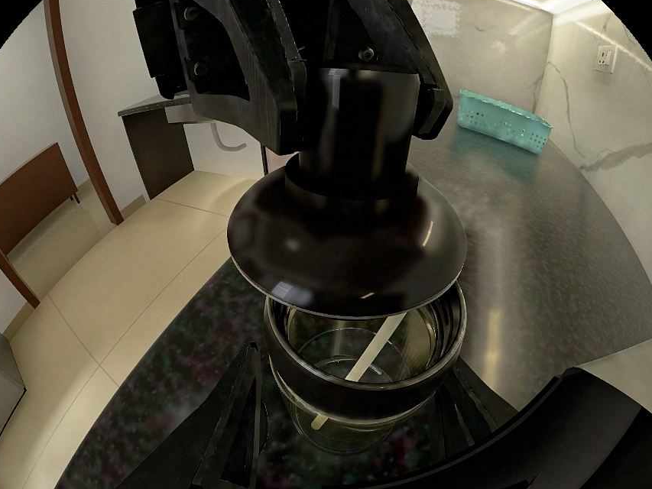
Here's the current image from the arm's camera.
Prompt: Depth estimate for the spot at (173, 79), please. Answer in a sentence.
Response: The spot at (173, 79) sits about 81 mm away.

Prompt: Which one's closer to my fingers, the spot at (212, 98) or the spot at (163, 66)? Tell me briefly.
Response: The spot at (212, 98).

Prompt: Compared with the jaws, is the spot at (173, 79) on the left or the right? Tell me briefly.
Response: Left for the spot at (173, 79).

